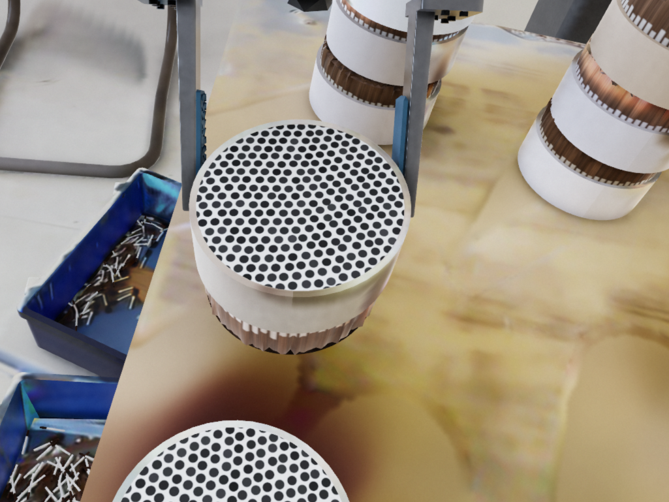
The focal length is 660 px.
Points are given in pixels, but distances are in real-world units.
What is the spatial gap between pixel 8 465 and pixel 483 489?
1.014 meters

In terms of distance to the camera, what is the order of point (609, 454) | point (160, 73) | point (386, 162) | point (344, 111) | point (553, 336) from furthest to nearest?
point (160, 73) > point (344, 111) > point (553, 336) > point (609, 454) > point (386, 162)

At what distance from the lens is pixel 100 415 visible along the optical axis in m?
1.214

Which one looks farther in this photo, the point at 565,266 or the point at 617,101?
the point at 565,266

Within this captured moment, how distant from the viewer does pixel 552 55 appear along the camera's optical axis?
63.2 centimetres

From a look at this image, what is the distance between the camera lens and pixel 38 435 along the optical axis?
3.811ft

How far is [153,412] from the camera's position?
0.342 meters

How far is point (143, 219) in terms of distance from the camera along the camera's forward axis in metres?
1.524

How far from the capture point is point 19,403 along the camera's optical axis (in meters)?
1.109

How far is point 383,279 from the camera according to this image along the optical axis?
0.286 meters

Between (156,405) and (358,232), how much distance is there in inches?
5.98

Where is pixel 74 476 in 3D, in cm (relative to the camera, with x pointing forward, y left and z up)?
(113.1, 44.9, -39.0)

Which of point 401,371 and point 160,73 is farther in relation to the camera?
point 160,73

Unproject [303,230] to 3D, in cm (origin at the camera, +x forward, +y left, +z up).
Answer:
(27.6, 1.3, 0.9)

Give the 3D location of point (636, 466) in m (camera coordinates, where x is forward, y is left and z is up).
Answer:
(0.376, -0.170, -0.121)

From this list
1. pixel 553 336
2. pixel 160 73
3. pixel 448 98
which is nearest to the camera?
pixel 553 336

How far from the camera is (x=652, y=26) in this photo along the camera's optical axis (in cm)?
39.2

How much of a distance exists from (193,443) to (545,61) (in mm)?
506

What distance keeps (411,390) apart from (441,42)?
0.233 meters

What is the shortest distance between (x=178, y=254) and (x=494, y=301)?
0.671 ft

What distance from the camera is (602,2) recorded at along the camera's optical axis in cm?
79.9

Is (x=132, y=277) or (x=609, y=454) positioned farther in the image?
(x=132, y=277)

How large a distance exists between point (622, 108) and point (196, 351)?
30.6 cm
